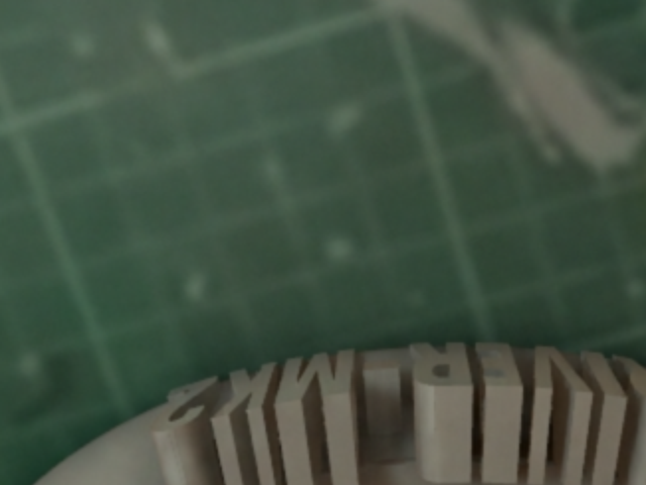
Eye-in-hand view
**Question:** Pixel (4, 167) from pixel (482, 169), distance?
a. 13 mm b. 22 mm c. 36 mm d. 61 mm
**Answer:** d

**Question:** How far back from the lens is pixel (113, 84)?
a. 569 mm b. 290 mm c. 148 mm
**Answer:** c

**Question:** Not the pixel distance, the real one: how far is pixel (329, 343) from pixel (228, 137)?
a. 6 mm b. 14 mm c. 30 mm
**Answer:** c

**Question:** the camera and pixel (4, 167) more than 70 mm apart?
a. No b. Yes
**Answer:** b

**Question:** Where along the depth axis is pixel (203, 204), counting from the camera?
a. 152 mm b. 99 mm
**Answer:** a

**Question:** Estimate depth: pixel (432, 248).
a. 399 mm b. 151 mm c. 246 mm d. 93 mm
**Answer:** b

